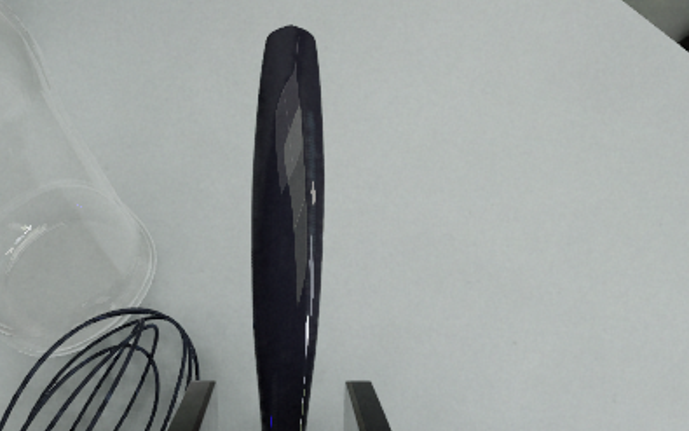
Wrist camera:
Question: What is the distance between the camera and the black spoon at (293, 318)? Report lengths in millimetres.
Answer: 108 millimetres

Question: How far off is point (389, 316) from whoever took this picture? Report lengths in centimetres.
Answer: 22.8 centimetres

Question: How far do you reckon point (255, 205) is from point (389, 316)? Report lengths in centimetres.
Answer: 13.7 centimetres

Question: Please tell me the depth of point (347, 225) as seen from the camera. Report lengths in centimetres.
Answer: 25.3 centimetres

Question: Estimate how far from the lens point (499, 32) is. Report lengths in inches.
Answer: 13.6 inches

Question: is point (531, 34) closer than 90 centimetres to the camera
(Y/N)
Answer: Y

